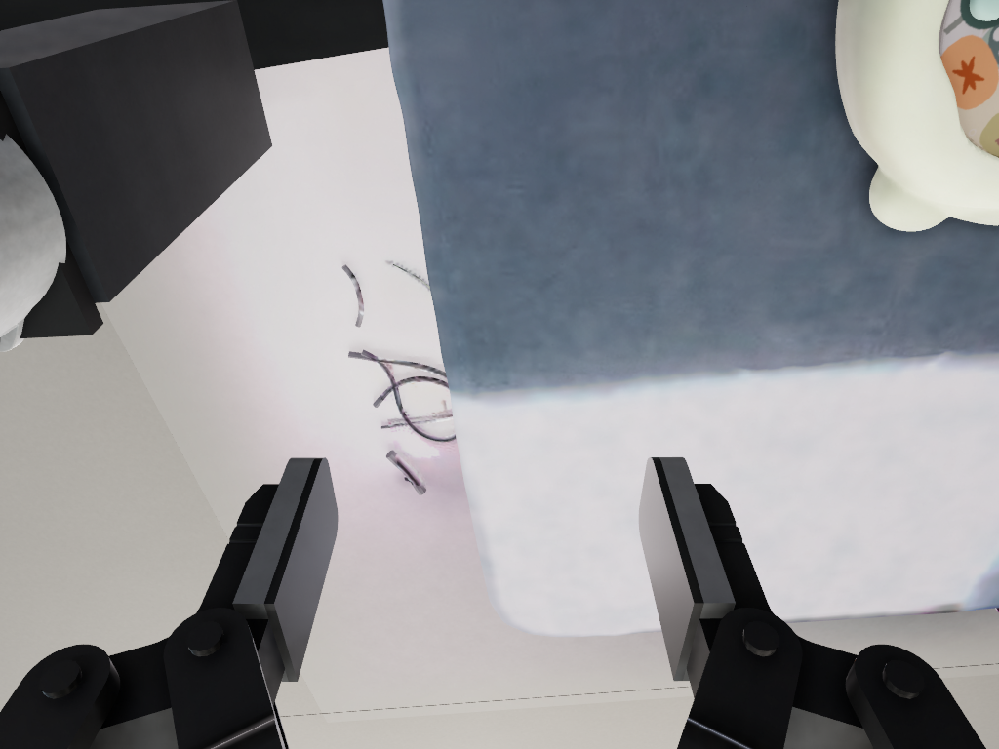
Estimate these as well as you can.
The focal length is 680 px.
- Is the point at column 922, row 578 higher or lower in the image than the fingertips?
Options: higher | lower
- lower
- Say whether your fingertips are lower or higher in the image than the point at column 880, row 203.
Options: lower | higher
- lower
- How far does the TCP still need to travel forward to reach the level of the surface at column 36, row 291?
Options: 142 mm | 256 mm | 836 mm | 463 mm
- 256 mm
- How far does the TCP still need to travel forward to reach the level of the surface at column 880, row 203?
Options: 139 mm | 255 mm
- 255 mm
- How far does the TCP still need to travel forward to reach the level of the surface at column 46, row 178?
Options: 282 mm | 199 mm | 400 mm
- 282 mm
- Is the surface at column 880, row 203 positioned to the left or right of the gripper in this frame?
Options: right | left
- right
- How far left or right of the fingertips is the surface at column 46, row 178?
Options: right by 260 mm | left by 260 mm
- left by 260 mm
